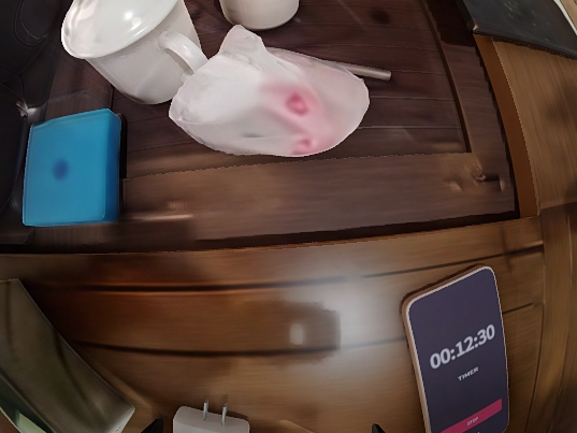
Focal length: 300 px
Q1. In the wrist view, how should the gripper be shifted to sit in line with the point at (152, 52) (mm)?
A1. Left by 80 mm, then up by 183 mm

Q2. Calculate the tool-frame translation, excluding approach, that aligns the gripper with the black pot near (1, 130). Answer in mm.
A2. Left by 247 mm, then up by 149 mm

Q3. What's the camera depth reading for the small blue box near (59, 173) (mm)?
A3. Approx. 193 mm

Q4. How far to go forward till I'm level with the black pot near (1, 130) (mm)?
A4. Approx. 96 mm

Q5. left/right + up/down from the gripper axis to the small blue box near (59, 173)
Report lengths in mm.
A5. Left by 171 mm, then up by 105 mm

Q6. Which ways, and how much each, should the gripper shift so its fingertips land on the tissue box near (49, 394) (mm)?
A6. Left by 140 mm, then down by 29 mm, then forward by 13 mm

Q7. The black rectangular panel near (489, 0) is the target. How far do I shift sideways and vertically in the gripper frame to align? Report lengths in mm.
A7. Right by 201 mm, then up by 273 mm

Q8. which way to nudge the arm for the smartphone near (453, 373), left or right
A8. Right

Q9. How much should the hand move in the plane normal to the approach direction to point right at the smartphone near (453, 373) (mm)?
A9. Right by 126 mm, then down by 33 mm

